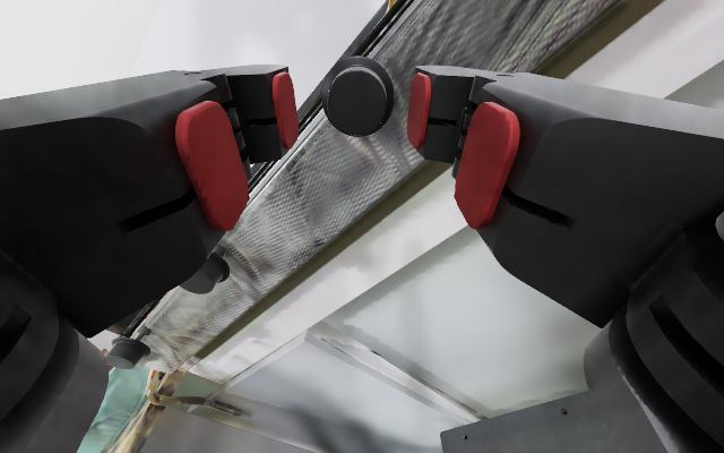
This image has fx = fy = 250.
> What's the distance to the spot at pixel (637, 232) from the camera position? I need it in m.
about 0.046 meters
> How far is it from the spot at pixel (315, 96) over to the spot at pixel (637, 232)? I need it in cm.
about 62.8 centimeters
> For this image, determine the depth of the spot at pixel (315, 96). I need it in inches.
about 22.7 inches
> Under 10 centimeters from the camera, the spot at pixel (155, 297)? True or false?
true
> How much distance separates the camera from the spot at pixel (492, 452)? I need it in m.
about 0.482 meters
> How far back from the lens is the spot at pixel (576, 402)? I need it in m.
about 0.443 meters
